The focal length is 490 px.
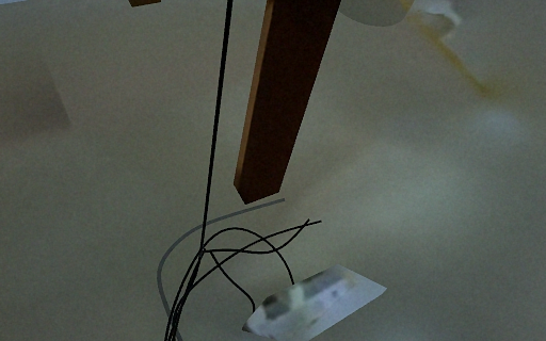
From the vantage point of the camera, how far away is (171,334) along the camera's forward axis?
0.851 meters

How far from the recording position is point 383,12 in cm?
144.6

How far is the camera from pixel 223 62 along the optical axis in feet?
1.689

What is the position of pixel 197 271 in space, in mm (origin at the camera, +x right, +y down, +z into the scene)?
(-139, 186, 901)

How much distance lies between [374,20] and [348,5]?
0.302ft

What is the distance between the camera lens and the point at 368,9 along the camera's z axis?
144.1 centimetres

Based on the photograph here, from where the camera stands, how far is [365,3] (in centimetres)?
143.0

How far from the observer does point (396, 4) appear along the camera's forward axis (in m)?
1.429

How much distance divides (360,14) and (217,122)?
101.9cm

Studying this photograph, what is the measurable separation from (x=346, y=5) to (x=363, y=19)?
66mm

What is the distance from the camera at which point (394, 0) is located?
4.634 ft

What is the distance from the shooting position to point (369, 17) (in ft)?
4.807

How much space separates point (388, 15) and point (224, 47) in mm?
1094

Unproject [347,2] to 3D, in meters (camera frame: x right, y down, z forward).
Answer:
(0.221, -0.502, 1.462)

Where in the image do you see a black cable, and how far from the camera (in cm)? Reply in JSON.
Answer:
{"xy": [223, 53], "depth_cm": 50.6}
